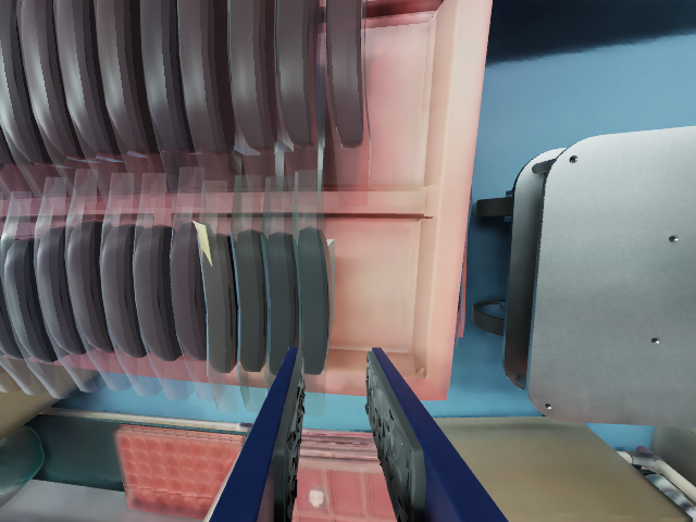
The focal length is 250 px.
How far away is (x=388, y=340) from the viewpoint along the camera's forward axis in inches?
7.85

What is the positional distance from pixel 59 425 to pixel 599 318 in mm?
1870

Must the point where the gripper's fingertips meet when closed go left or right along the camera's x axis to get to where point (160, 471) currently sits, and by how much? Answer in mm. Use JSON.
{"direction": "left", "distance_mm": 760}

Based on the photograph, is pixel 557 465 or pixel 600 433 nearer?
pixel 557 465

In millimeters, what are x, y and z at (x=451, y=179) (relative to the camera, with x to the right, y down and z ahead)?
(60, -48, 158)

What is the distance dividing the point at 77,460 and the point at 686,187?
2073mm

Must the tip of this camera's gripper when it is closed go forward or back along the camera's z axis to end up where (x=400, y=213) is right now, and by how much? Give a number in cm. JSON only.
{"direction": "forward", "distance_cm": 7.3}

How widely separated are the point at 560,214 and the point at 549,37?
60.7 cm

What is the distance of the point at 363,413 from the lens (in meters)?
0.96

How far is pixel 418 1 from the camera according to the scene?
0.15 metres

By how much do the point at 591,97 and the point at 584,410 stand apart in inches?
30.95

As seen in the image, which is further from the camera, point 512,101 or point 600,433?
point 600,433

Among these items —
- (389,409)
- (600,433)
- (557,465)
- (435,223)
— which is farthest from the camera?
(600,433)

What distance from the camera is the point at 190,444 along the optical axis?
0.90m

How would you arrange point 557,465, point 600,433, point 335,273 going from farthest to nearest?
1. point 600,433
2. point 557,465
3. point 335,273

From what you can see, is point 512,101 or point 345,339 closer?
point 345,339

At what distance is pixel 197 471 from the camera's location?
3.023ft

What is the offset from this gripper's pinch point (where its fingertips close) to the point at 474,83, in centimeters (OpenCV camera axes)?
(7.4, -14.6, 4.8)

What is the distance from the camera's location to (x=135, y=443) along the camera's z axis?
2.995 ft

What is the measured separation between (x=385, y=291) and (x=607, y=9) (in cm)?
105.3

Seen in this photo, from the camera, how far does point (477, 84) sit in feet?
0.49

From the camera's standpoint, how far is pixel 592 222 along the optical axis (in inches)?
18.34

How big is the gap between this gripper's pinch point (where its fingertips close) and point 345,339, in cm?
10.1

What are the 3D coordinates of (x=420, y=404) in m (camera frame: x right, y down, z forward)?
(0.017, 0.036, 0.065)

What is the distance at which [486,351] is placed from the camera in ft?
2.95

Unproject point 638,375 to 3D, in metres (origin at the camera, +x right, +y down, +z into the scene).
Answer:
(0.513, 0.206, 0.513)

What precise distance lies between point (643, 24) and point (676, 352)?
0.81 meters
